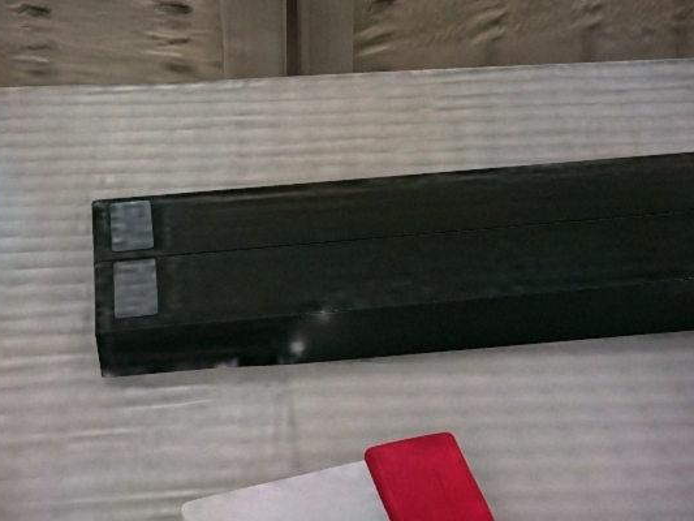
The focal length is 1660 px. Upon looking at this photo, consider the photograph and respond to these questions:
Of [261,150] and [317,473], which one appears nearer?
[317,473]

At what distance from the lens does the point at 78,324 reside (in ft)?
1.489

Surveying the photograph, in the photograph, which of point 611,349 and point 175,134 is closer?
point 611,349

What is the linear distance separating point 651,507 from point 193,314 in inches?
4.96

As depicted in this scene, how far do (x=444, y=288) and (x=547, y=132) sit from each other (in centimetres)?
11.7

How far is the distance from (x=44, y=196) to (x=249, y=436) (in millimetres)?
128

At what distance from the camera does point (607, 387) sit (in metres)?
0.433

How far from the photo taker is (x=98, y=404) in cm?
42.7

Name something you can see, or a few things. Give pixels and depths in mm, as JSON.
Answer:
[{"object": "long black flat bar", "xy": [594, 266], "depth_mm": 445}]

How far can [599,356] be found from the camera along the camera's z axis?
444 millimetres

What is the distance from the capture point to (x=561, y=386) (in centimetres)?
43.4

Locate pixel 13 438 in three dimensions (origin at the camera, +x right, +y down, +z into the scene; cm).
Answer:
(-8.3, 4.4, 41.4)

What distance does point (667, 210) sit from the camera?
1.527 feet

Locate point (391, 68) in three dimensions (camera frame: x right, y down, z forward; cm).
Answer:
(2.0, -8.7, 74.7)

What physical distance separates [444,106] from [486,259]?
0.114 metres

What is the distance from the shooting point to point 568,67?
57.1 centimetres

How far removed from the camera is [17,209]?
498 mm
